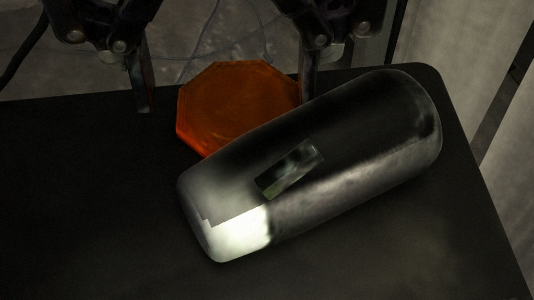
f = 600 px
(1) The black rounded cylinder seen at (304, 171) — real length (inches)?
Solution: 4.4
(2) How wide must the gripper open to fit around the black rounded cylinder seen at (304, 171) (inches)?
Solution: 1.9
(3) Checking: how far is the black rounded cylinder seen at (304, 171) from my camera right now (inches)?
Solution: 8.2
